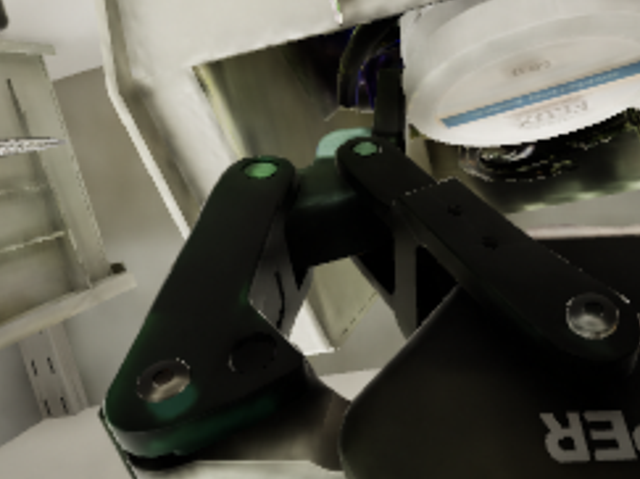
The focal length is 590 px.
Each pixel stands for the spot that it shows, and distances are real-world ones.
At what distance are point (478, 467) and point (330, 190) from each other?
0.060 meters

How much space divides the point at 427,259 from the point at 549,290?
0.084 feet

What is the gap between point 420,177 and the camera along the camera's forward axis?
103 millimetres

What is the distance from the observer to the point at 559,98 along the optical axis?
5.16 inches

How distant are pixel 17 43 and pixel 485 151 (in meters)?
0.303

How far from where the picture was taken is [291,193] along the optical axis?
10.7 cm

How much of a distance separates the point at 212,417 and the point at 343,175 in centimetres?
5.2

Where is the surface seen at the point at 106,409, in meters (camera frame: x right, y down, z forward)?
(-0.023, 0.019, 0.074)

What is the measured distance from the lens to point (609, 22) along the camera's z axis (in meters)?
0.100

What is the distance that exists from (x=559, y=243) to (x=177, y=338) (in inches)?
2.22

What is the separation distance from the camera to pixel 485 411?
0.068 m

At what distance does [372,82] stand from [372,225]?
0.218ft

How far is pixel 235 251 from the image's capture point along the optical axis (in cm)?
9.3

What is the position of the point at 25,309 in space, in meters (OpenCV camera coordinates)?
(-0.172, 0.040, 0.403)

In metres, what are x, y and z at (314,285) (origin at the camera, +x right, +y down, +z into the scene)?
(0.000, 0.012, 0.169)

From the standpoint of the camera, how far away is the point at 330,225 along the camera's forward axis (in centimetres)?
11.2

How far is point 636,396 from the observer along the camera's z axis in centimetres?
6.6

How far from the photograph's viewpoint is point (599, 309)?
0.067 meters
